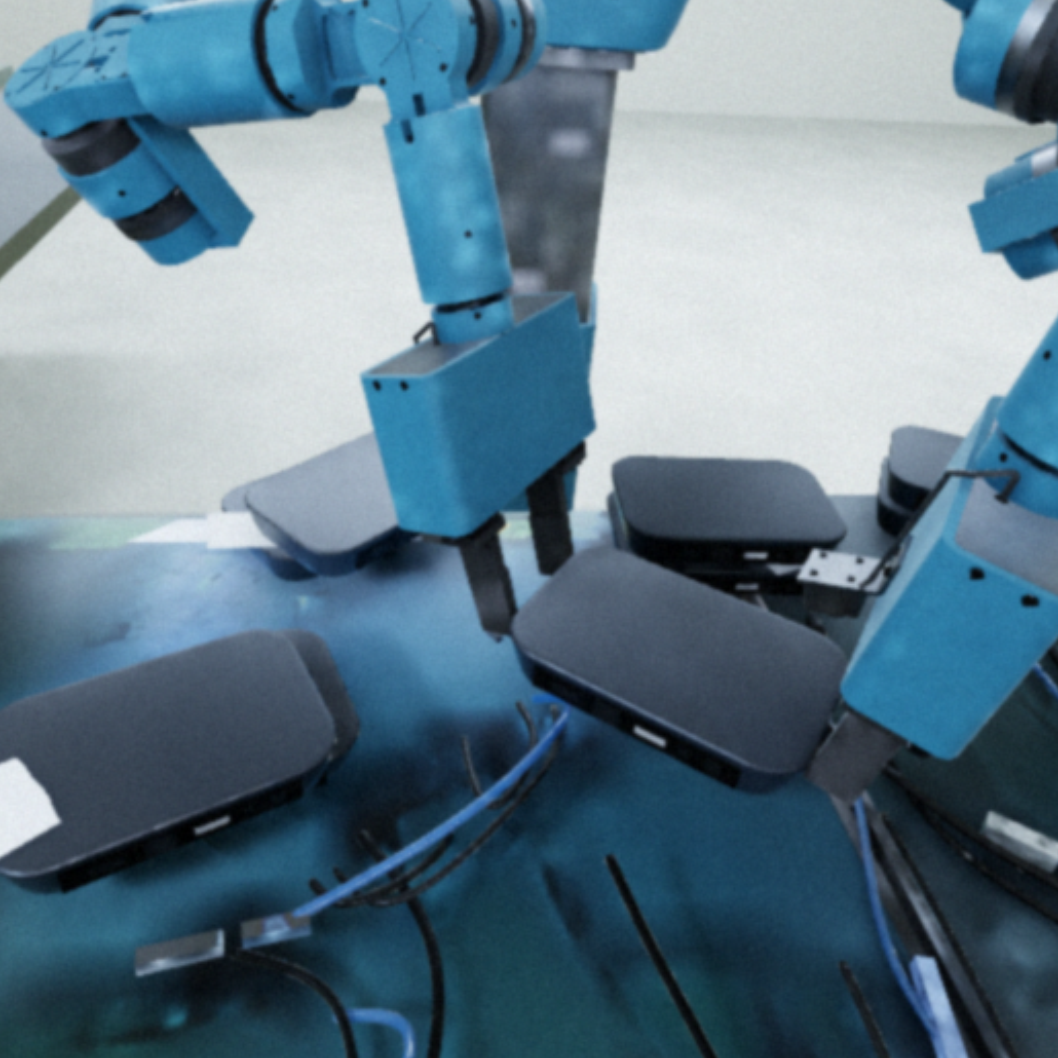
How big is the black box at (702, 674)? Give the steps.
True size ~ 16.3 cm
Opposite edges: (536, 591), (823, 734)
Size in pixels = sqrt((823 - 536)**2 + (734 - 591)**2) = 321 px
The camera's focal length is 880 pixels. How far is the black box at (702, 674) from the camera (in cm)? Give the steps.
Depth = focal length * true size / size in pixels = 880 * 16.3 / 321 = 44.7 cm
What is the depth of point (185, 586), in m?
0.635
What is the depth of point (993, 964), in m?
0.433
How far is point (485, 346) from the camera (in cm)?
43.0
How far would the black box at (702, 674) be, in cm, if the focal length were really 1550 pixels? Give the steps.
Depth = focal length * true size / size in pixels = 1550 * 16.3 / 321 = 78.7 cm
